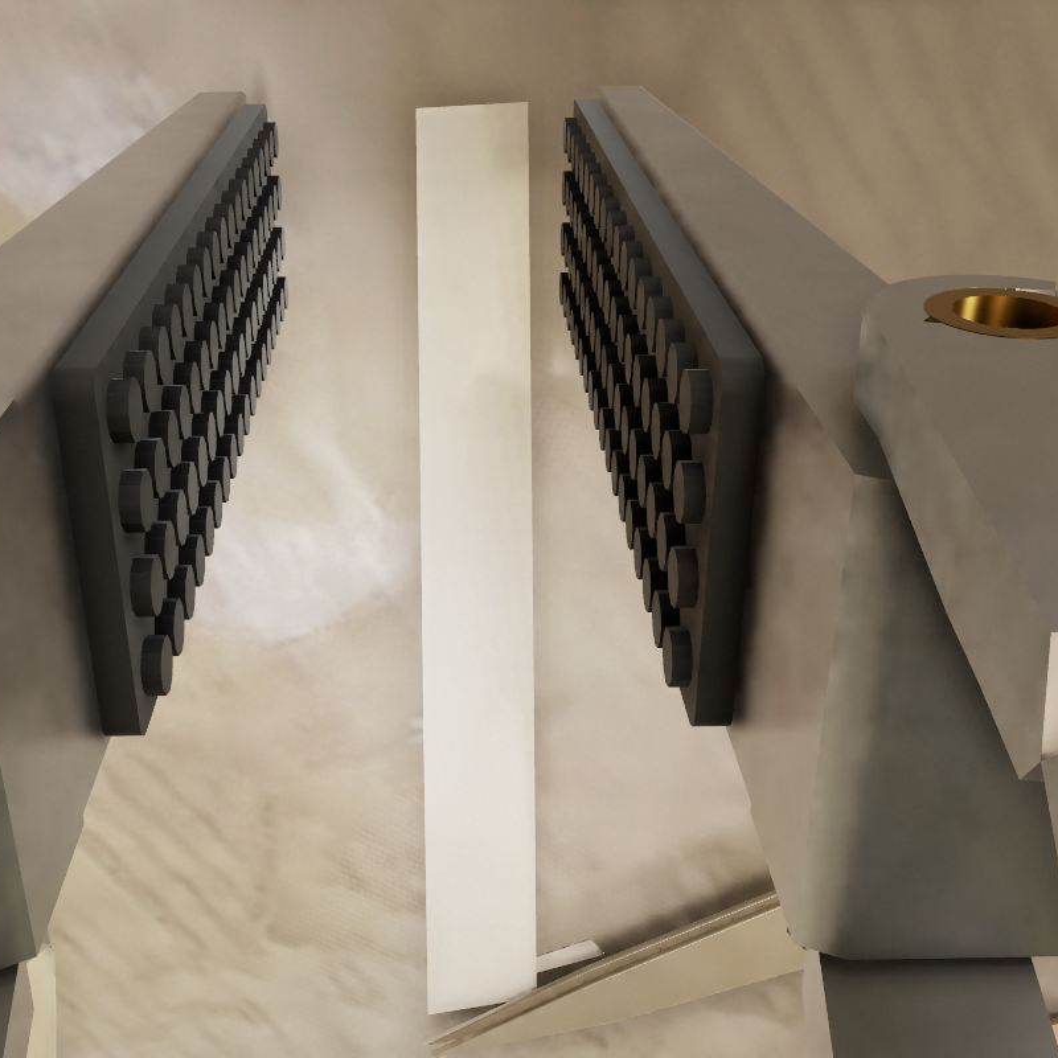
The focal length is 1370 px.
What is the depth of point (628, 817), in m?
0.220
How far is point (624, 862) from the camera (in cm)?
22.4
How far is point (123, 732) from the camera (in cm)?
7.0
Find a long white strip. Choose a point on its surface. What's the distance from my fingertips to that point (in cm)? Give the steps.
Where the fingertips would meet: pixel (422, 212), depth ≈ 13.0 cm
Long white strip: pixel (478, 281), depth ≈ 17.9 cm
Ahead = object depth - fingertip depth = 17.9 - 13.0 = 4.9 cm
Right of the fingertips ≈ 0.6 cm
Down from the fingertips ≈ -0.2 cm
Straight-line distance = √(ahead² + right² + down²) = √(4.9² + 0.6² + (-0.2)²) = 4.9 cm
